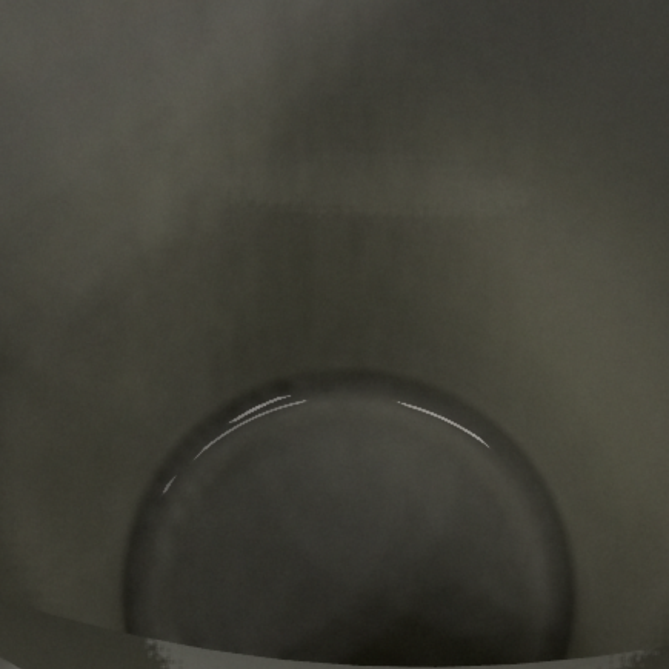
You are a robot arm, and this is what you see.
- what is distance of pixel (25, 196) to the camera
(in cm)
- Approx. 8.1 centimetres
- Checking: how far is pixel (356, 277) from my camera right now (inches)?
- Approx. 4.7 inches
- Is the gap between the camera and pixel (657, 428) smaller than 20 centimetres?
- Yes
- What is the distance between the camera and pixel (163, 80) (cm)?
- Approx. 8.7 centimetres
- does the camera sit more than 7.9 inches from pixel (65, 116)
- No
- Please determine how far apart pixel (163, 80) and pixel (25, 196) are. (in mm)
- Approx. 18 millimetres
